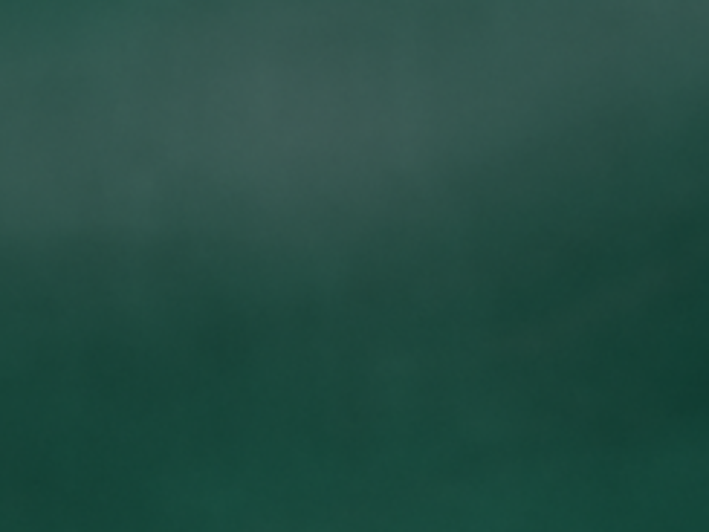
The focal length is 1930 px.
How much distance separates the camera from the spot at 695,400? It's 22.7 cm away.
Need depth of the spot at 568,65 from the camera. Roughly 21.6 cm.
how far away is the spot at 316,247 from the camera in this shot 21.5 cm or so.
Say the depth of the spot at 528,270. The camera is 22.0 cm from the spot at 528,270.
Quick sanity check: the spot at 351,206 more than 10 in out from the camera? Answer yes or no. No.
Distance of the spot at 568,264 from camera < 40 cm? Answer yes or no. Yes.
